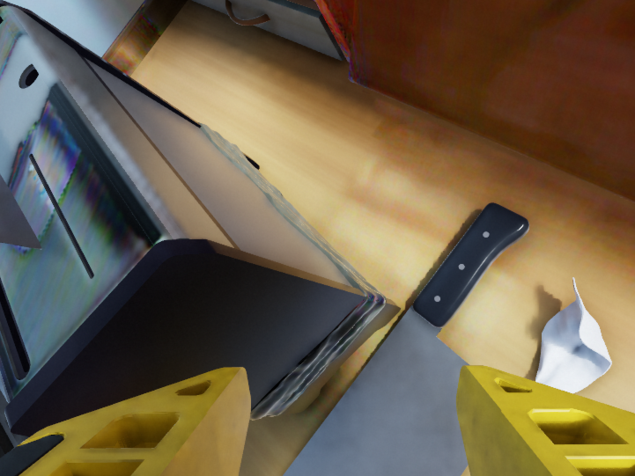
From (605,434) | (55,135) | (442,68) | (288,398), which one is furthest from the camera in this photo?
(442,68)

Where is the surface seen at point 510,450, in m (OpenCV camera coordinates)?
(0.032, 0.035, 0.063)

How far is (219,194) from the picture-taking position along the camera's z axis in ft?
0.686

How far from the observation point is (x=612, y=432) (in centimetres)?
5.9

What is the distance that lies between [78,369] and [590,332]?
24.3 cm

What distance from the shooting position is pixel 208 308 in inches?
5.70

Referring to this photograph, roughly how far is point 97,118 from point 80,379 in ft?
0.319

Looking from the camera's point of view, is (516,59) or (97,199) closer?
(97,199)

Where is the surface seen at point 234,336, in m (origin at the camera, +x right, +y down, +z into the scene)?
(-0.033, 0.041, 0.169)

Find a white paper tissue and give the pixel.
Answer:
(582, 353)

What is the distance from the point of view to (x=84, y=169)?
149 mm

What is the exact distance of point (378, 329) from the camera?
0.296 m

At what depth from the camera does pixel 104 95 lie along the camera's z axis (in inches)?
8.15

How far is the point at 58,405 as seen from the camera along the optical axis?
0.425 ft

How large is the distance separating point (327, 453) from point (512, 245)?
0.199 metres

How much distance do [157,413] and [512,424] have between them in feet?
0.197

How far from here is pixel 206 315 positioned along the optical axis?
0.482 feet

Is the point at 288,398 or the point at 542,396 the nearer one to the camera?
the point at 542,396
